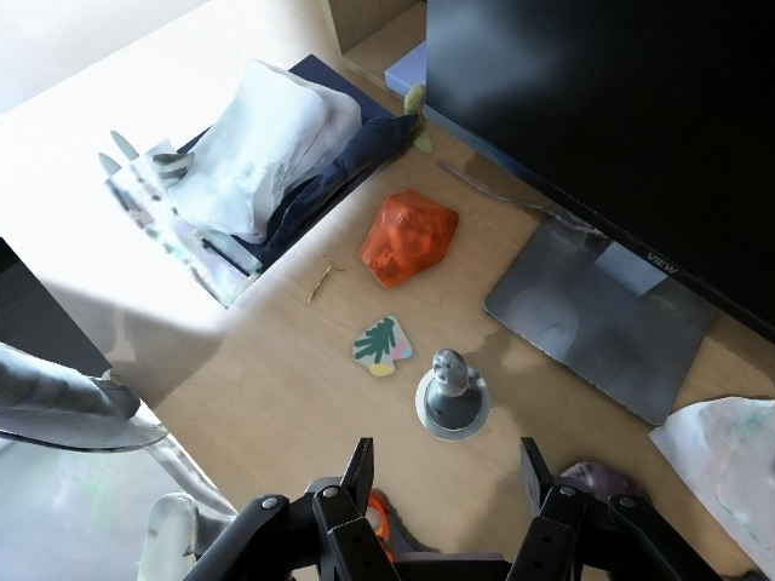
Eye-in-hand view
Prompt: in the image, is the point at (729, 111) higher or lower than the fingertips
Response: higher

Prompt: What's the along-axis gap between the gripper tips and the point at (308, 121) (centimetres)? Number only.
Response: 26.3

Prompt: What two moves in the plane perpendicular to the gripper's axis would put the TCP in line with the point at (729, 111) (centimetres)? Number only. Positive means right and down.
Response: [15.7, -17.6]

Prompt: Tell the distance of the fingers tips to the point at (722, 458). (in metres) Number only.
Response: 0.393

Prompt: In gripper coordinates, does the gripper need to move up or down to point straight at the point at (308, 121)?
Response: up

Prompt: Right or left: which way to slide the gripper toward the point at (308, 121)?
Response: left

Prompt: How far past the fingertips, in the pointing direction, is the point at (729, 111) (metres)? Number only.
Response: 0.035

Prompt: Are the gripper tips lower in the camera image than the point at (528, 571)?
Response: no

